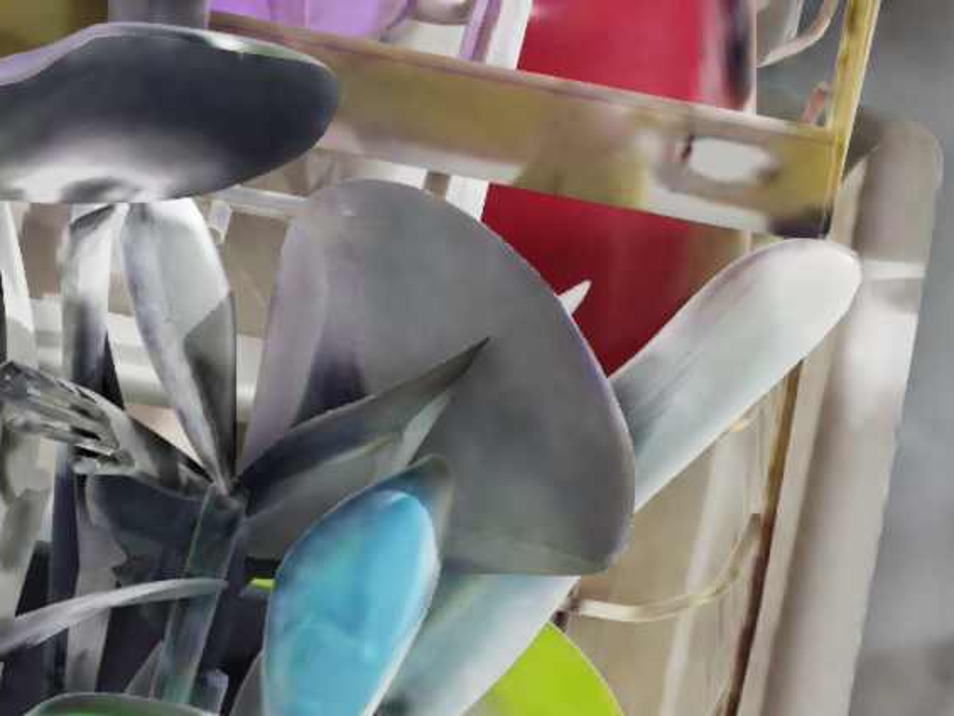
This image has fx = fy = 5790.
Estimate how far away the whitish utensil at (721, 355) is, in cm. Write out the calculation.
Real size ≈ 1.2 cm
Edge pixels: (680, 311), (759, 396)
Size in the image = √((759 - 680)² + (396 - 311)²) = 116 px
Depth = focal length · real size / size in the image = 5790 · 1.2 / 116 = 59.9 cm
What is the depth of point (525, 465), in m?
0.595
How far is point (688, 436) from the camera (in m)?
0.598
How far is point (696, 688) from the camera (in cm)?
100.0
